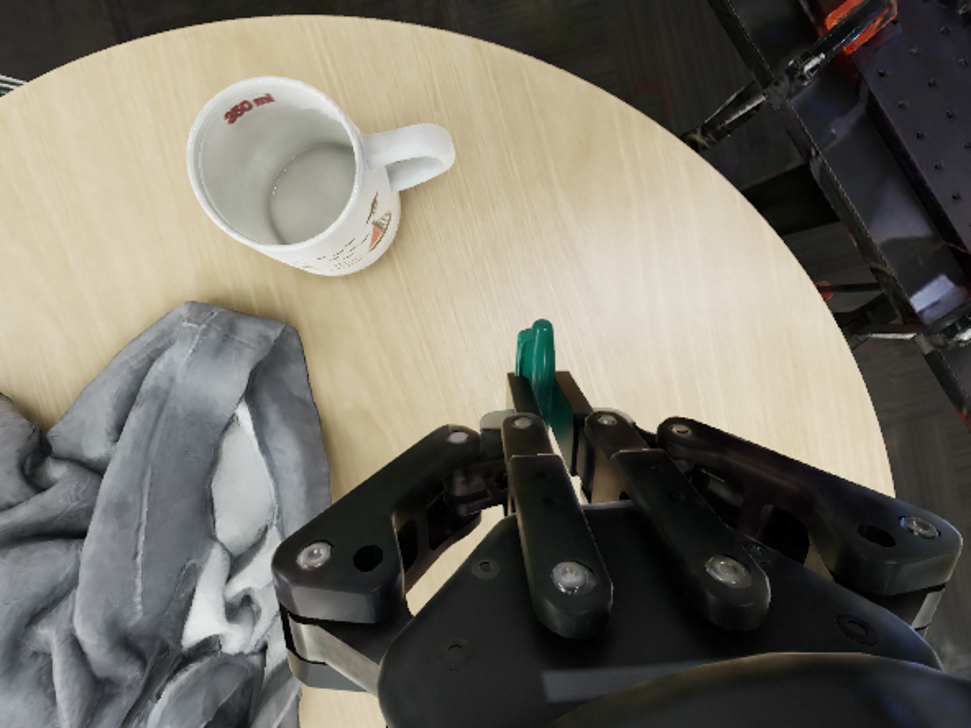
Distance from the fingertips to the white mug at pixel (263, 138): 24.1 cm.
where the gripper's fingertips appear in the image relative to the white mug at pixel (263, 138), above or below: Below.
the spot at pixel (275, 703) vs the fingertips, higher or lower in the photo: Lower.
